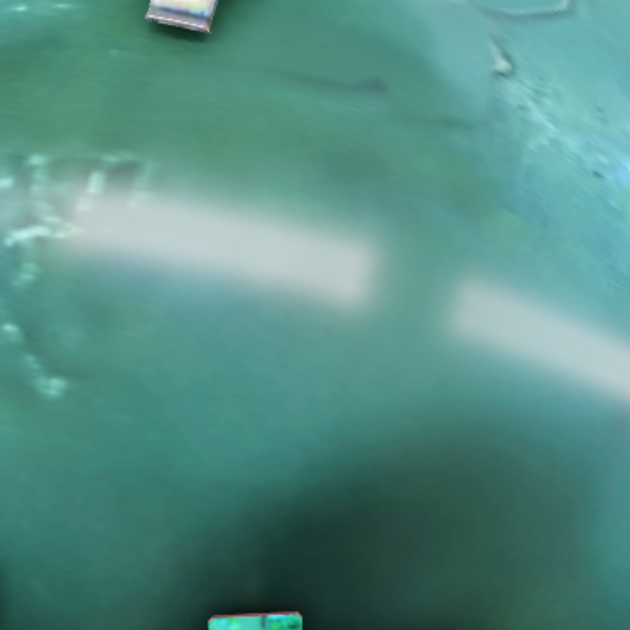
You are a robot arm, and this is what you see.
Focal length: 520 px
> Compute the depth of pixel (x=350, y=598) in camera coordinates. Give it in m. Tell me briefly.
Pixel (x=350, y=598) appears at a camera distance of 0.109 metres.
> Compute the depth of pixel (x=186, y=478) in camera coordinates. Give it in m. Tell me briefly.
Pixel (x=186, y=478) appears at a camera distance of 0.102 metres.
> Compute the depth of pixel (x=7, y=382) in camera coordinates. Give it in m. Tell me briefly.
Pixel (x=7, y=382) appears at a camera distance of 0.095 metres.
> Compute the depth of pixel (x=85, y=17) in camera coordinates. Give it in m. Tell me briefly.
Pixel (x=85, y=17) appears at a camera distance of 0.098 metres.
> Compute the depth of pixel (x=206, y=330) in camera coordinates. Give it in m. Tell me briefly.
Pixel (x=206, y=330) appears at a camera distance of 0.103 metres.
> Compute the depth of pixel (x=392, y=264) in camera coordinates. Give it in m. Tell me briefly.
Pixel (x=392, y=264) appears at a camera distance of 0.110 metres.
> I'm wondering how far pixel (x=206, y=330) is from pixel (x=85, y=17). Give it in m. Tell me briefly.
Between pixel (x=85, y=17) and pixel (x=206, y=330), the distance is 0.078 metres.
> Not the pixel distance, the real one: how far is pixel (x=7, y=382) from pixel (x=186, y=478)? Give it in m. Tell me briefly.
The distance of pixel (x=7, y=382) from pixel (x=186, y=478) is about 0.044 metres.
